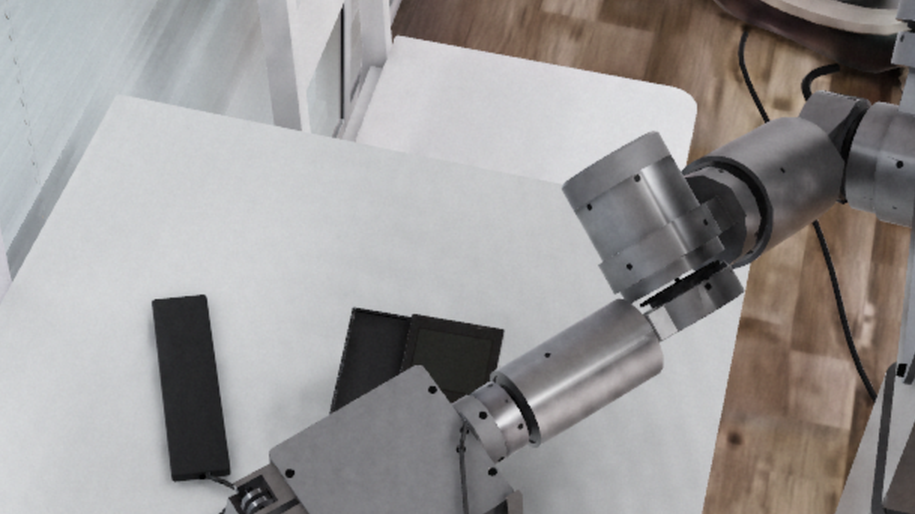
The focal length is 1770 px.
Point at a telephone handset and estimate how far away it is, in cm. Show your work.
Position in the image: (188, 406)
Opposite edges: (162, 391), (219, 384)
Size in the image = sqrt((219 - 162)^2 + (391 - 384)^2) = 57 px
Physical size: about 4.6 cm
Distance from the camera = focal length * physical size / size in the image = 1770 * 4.6 / 57 = 142.8 cm
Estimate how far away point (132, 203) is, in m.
1.562
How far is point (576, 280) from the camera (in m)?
1.539
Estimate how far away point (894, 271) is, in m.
2.654
